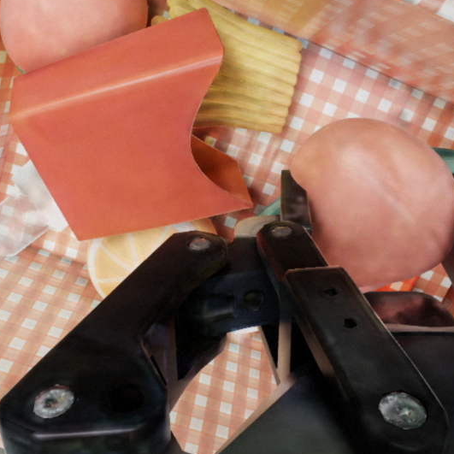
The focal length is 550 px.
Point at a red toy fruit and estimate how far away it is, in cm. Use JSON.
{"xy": [350, 165], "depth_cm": 14.1}
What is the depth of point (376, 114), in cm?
23.4
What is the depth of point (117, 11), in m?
0.183
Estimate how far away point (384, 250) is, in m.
0.142
